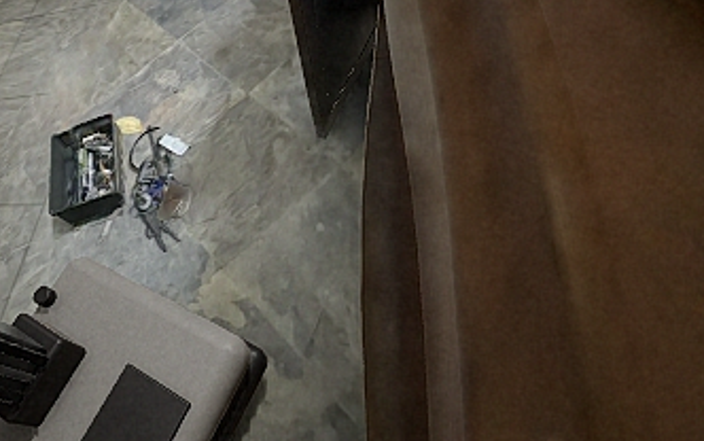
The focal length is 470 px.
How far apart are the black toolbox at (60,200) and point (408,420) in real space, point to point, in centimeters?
130.0
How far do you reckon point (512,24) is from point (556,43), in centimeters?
1.2
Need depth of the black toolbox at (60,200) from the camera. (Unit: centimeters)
115.9
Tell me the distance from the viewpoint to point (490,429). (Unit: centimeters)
9.5
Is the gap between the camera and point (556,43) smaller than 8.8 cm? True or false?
false
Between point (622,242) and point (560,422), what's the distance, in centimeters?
3.9
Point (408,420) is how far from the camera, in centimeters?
18.5
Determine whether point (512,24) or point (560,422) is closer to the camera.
point (560,422)
